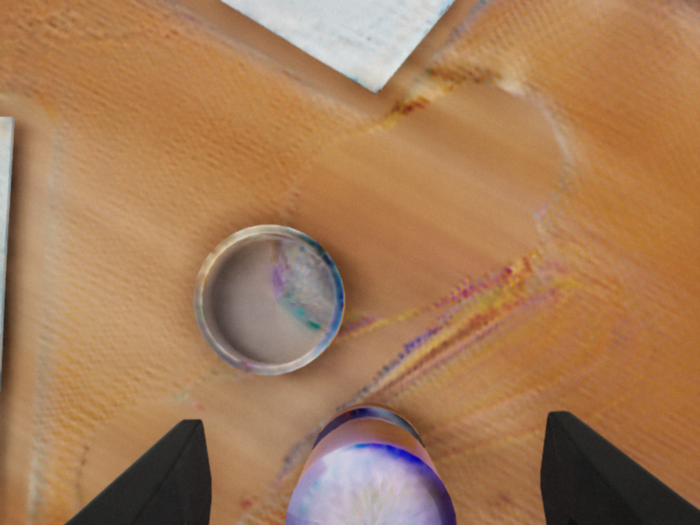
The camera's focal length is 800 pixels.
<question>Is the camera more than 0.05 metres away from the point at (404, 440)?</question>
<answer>yes</answer>
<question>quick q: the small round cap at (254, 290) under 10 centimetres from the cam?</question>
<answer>no</answer>
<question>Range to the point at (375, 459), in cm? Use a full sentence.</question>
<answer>From the lens, the point at (375, 459) is about 9.7 centimetres away.</answer>
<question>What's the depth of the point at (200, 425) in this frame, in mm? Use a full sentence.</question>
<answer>Measured from the camera, the point at (200, 425) is 112 millimetres away.</answer>
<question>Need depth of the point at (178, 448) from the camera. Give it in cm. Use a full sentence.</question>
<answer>Seen from the camera, the point at (178, 448) lies at a depth of 10.1 centimetres.</answer>
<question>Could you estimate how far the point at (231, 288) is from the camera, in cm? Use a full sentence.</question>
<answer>Measured from the camera, the point at (231, 288) is 15.2 centimetres away.</answer>
